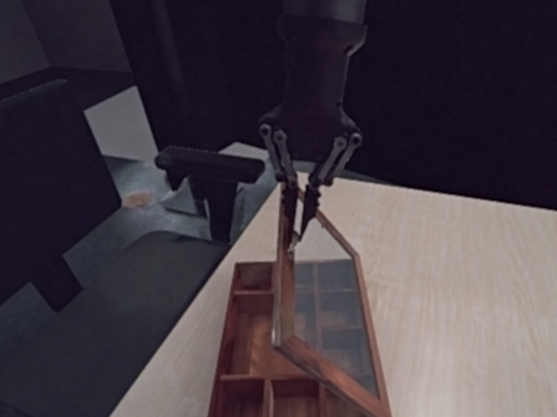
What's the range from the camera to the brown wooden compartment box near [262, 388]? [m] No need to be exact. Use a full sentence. The brown wooden compartment box near [262, 388] sits about 0.43 m away.
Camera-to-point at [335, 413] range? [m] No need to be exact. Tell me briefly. 0.42 m, roughly.
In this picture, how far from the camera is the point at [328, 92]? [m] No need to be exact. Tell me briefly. 0.29 m or so.
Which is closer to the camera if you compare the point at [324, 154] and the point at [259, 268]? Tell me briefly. The point at [324, 154] is in front.
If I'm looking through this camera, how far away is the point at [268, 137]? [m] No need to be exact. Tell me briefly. 0.31 m or so.
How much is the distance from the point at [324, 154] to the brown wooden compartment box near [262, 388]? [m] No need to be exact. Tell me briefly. Roughly 0.30 m in a straight line.
